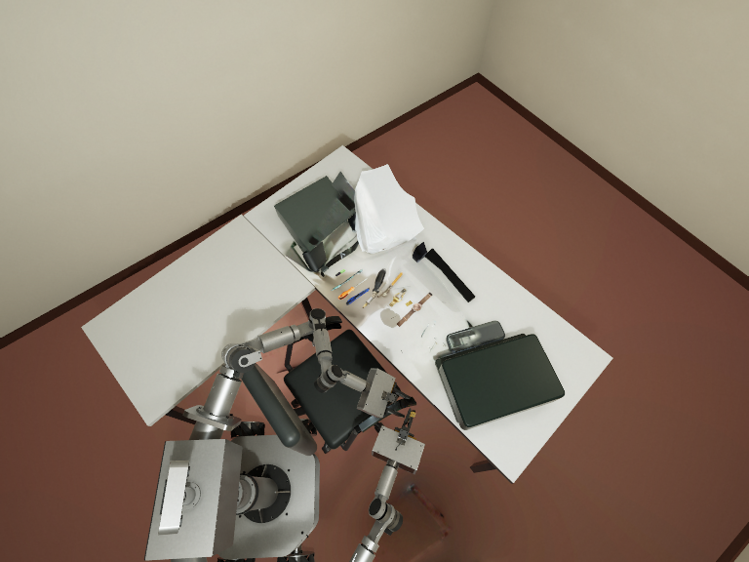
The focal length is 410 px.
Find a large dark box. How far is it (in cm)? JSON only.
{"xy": [517, 388], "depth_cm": 159.4}
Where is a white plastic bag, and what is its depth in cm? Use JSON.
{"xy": [389, 212], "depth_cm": 198.3}
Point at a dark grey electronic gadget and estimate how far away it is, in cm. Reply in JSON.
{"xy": [470, 334], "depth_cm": 181.5}
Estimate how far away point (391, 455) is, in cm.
122.0
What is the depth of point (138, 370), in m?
1.787
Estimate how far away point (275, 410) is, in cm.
148.8
